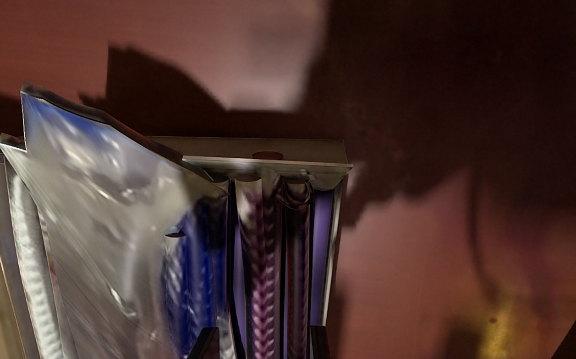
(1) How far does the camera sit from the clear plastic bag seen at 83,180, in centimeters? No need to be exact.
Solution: 16 centimeters.
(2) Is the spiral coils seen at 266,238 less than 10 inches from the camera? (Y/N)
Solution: Y.
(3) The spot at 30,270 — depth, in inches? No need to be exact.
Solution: 8 inches.
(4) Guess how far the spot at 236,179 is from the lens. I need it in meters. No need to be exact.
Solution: 0.16 meters.
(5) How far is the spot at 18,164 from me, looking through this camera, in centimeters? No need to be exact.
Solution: 17 centimeters.
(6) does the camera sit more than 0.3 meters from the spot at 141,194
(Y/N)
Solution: N.
